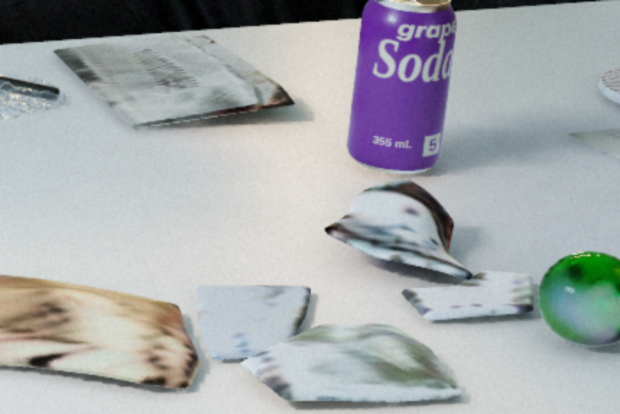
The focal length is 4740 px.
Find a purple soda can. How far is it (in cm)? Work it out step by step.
Location: (406, 142)
Edges: (355, 72), (449, 83)
Apparent size = sqrt((449 - 355)**2 + (83 - 72)**2) = 95 px
True size ~ 6.5 cm
Depth = focal length * true size / apparent size = 4740 * 6.5 / 95 = 324.3 cm
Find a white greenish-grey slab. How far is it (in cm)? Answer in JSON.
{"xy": [383, 362], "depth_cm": 287.3}
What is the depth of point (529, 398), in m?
2.873
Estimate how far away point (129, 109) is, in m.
3.326
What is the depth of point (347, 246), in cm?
311.1
